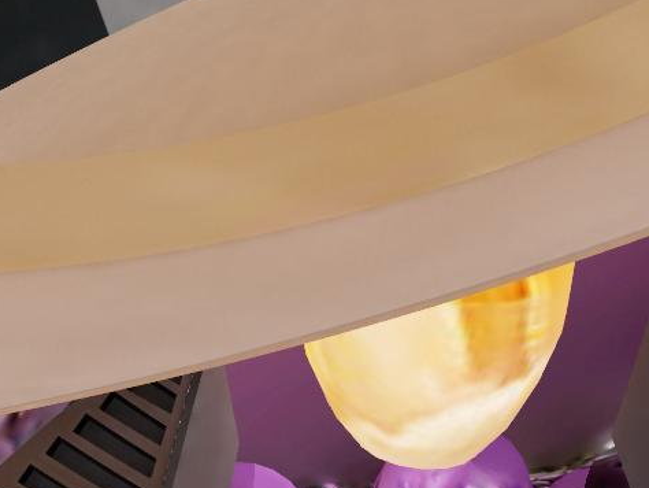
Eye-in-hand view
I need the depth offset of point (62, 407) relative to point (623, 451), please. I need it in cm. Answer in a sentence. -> The depth offset of point (62, 407) relative to point (623, 451) is 2.8 cm.
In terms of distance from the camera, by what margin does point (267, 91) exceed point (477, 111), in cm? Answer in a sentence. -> The distance from the camera to point (267, 91) exceeds that to point (477, 111) by 5.5 cm.
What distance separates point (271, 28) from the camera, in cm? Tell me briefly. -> The camera is separated from point (271, 28) by 9.8 cm.
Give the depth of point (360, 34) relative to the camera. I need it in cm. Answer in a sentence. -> From the viewpoint of this photo, point (360, 34) is 7.8 cm away.
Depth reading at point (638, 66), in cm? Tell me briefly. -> In camera coordinates, point (638, 66) has a depth of 1.9 cm.
